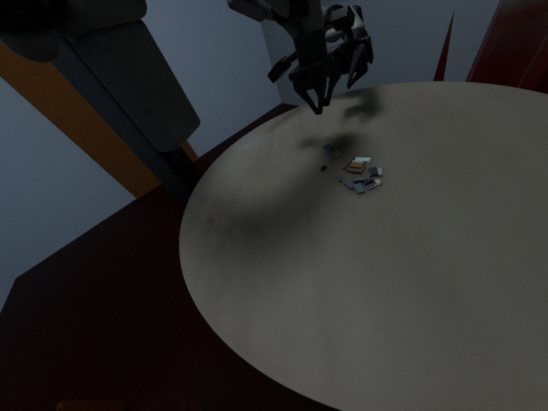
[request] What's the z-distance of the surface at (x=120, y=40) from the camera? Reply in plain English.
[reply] Somewhere near 41.3 cm.
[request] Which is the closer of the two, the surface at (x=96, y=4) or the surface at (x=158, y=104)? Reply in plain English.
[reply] Pretty sure it's the surface at (x=96, y=4).
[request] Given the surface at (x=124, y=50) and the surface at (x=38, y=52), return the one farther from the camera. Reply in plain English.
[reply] Probably the surface at (x=124, y=50).
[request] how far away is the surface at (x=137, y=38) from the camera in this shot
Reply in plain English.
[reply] Depth: 44.9 cm.
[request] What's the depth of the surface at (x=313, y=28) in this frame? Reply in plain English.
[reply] I'd say 33.3 cm.
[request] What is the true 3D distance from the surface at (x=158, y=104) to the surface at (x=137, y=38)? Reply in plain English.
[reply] Best guess: 14.2 cm.
